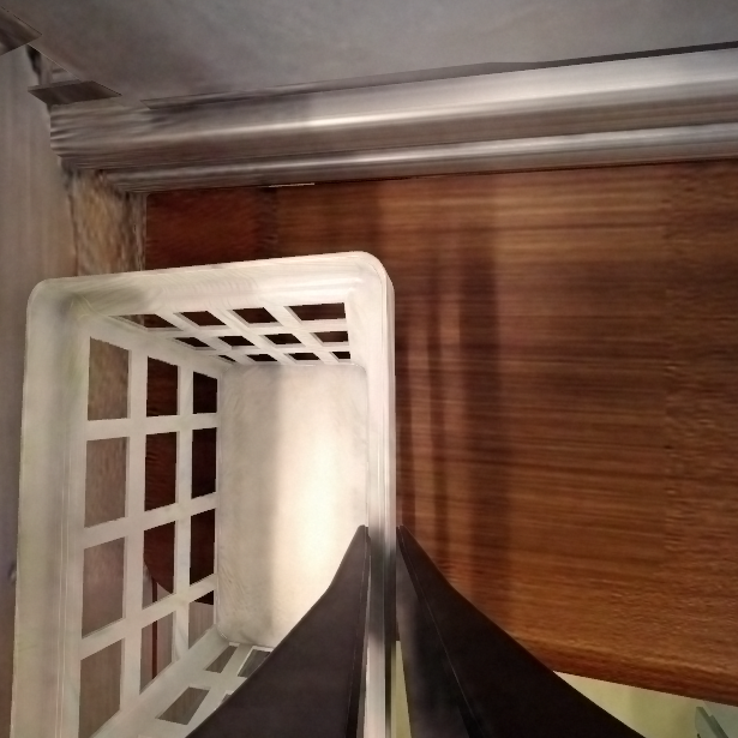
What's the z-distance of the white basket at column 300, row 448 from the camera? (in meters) Roughly 0.161 meters.
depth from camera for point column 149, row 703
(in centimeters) Roughly 14.0 centimeters.
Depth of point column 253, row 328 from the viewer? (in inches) Roughly 5.0 inches.
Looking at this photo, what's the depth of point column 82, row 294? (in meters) Roughly 0.121 meters.
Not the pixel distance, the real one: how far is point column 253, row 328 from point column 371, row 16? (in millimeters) Roughly 81 millimeters.
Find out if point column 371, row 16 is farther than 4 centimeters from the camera Yes.
